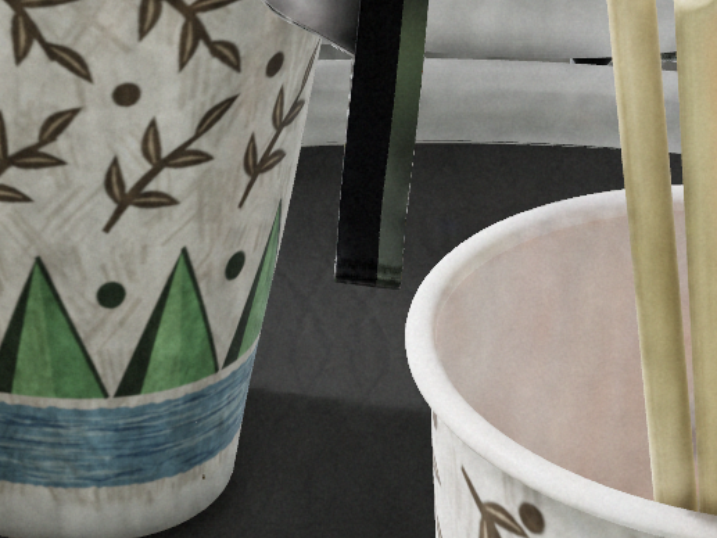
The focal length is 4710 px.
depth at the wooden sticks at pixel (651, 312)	0.501 m
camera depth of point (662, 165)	0.478 m
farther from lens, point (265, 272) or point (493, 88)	Point (493, 88)
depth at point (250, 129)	0.703 m
